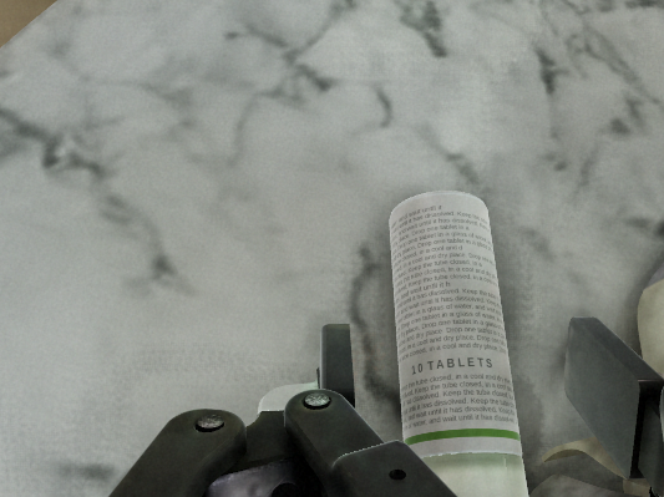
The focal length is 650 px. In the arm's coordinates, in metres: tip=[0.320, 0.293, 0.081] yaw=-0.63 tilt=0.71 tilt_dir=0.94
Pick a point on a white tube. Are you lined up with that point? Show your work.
White tube: at (455, 259)
Spot straight below the gripper: (443, 368)
Gap right in the picture ≈ 0.001 m
Gap up in the picture ≈ 0.022 m
Picture right, in the arm's axes = (cos(yaw), sin(yaw)) = (cos(-0.63), sin(-0.63)) = (0.808, -0.589)
Picture up, in the arm's axes = (-sin(yaw), cos(yaw)) = (0.589, 0.808)
Move = gap right · picture right + gap up · picture up = 0.001 · (0.808, -0.589) + 0.022 · (0.589, 0.808) = (0.014, 0.017) m
New position = tip + move = (0.320, 0.293) + (0.014, 0.017) = (0.334, 0.310) m
Distance to move = √(0.014² + 0.017²) = 0.022 m
Lined up (within 0.02 m)? 0.022 ≥ 0.02, so no
